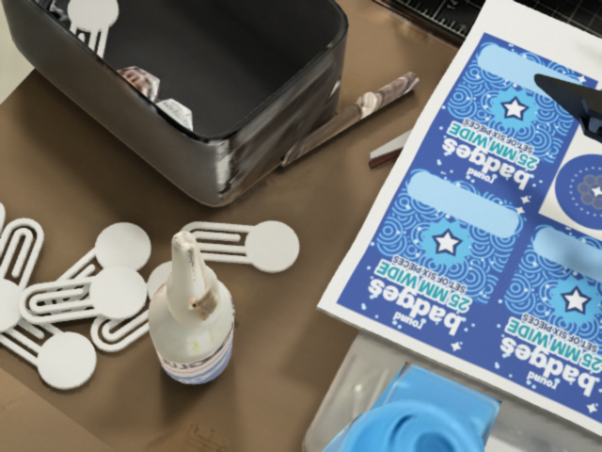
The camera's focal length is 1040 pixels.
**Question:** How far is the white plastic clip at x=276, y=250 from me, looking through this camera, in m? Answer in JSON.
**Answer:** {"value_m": 0.585}

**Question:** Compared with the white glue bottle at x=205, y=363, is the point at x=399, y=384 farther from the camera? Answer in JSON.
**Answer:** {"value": false}

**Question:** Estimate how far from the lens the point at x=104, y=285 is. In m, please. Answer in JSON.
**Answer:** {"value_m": 0.564}

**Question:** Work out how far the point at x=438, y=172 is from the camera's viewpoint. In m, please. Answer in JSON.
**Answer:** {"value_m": 0.547}

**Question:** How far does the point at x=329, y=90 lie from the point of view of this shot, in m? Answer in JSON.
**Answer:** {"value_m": 0.583}

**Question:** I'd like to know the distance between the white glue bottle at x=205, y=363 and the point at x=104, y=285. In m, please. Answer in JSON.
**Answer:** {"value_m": 0.090}

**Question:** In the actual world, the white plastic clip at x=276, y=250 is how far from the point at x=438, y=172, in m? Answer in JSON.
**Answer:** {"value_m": 0.103}

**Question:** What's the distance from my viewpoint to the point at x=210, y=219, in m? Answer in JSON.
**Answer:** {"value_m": 0.593}

